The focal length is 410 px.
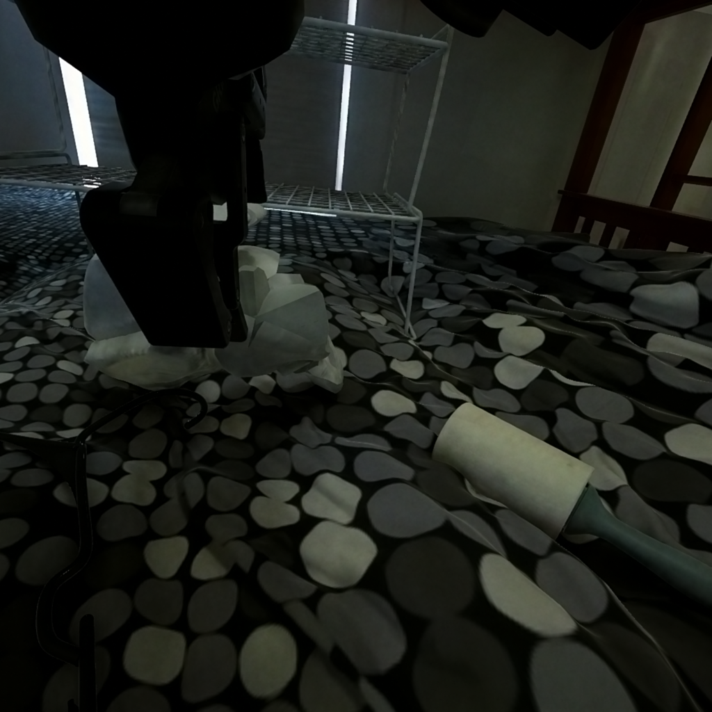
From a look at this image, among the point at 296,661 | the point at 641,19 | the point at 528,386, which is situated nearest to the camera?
the point at 296,661

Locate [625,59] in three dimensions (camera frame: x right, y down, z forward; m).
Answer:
(0.806, -0.887, 1.213)

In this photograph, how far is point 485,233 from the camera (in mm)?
1176

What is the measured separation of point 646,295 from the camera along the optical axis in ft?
2.092

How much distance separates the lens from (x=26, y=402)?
34.1 centimetres

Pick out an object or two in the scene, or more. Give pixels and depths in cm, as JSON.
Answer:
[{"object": "wire rack", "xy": [297, 190], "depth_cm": 67.0}, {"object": "lint roller", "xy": [560, 478], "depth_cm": 27.3}, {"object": "black coat hanger", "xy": [72, 470], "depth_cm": 26.5}, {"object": "wire shelf", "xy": [377, 34], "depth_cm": 43.1}]

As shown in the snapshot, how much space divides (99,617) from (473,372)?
0.427 metres

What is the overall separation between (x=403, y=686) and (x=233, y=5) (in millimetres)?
244

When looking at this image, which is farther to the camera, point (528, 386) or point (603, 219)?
point (603, 219)

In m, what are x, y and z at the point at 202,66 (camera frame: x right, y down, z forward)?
(-0.038, -0.071, 0.099)

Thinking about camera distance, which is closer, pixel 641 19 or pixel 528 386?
pixel 528 386

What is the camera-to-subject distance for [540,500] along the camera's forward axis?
0.897 feet

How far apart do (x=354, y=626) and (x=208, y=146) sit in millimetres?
210

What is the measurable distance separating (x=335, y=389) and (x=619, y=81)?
1.475m

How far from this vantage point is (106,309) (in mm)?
281

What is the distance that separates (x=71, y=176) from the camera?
54.5cm

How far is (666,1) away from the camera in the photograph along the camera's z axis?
107.0 centimetres

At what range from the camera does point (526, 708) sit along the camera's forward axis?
0.530 feet
